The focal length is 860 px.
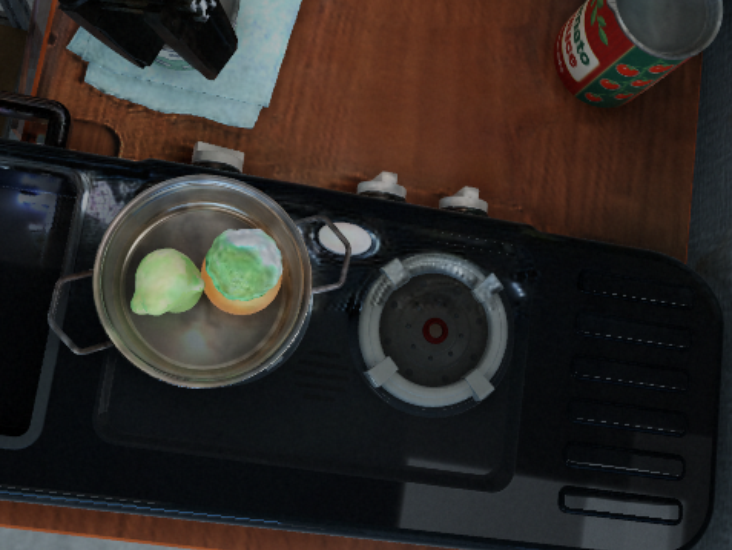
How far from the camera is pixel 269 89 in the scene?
0.498m

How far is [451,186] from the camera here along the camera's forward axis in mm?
514

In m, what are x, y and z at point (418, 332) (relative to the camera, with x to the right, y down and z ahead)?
(0.027, 0.030, 0.451)

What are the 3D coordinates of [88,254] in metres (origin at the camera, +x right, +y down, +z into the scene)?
(-0.138, -0.010, 0.429)

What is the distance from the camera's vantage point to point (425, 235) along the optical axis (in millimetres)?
463

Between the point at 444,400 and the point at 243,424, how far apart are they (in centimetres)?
10.4

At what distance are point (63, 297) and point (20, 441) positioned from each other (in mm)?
71

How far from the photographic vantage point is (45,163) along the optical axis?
431mm

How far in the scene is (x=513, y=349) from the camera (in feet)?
1.521

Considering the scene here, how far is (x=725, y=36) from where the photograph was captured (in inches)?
21.75

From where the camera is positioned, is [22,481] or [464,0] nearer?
[22,481]

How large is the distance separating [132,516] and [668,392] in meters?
0.297

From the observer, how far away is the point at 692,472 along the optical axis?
0.469 m

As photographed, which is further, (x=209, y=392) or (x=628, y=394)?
(x=628, y=394)

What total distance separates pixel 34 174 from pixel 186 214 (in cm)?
7.8

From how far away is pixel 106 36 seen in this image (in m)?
0.421

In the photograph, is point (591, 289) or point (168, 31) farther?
point (591, 289)
